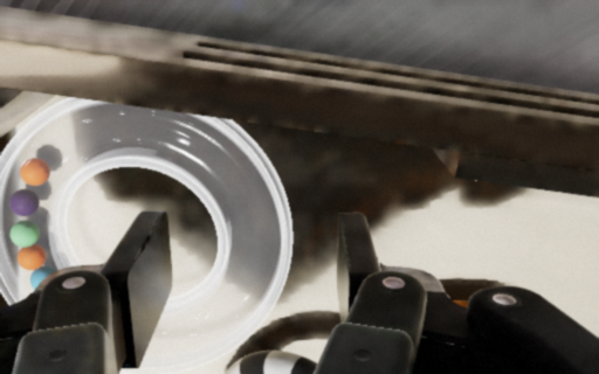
**Question:** left or right of the jaws: the surface at 498,237
**Answer:** right

**Question:** Determine the axial distance between the fingertips and the surface at 498,237. Give it in cm. Leave out the unit.
**Answer:** 2.0

**Question:** Is the surface at 469,186 at a distance of less than 13 cm from the tips of the gripper fingers?
**Answer:** yes

**Question:** From the camera's perspective on the wrist, up or down to point at the surface at 19,9?
**Answer:** up

